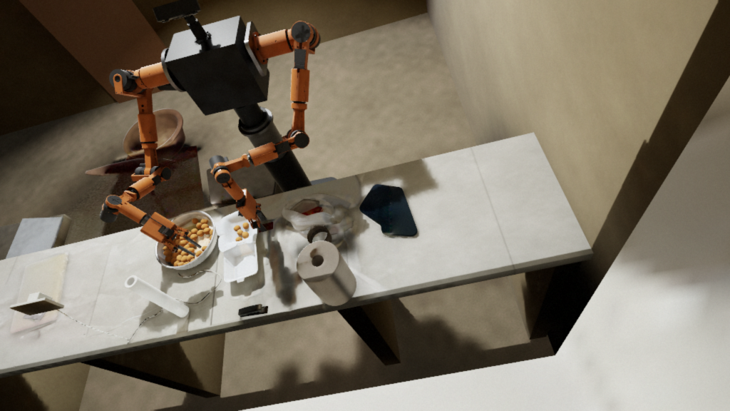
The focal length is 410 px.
Would you say point 460,57 or the dark blue slab located at 377,201 is farther from the camera? Reply in plain English.
Point 460,57, by depth.
Tell me how far into the scene the large white paper roll located at 327,266 sits, measured from the camera. [feet] A rough figure will do. Reply in plain English.
It's roughly 4 feet from the lens.
From the camera's point of view, which is nearer: the plastic carrier bag located at 305,203 or point 631,195? Reply in plain English.
That's point 631,195.
Identify whichever of the white foam takeaway box located at 247,263 and the white upright tube located at 148,289 lies farther from the camera. Reply in plain English.
The white foam takeaway box is farther.
From this vantage point, how far off is point 482,30 in feet? A rough figure will do. Reply in plain English.
It's roughly 7 feet from the lens.
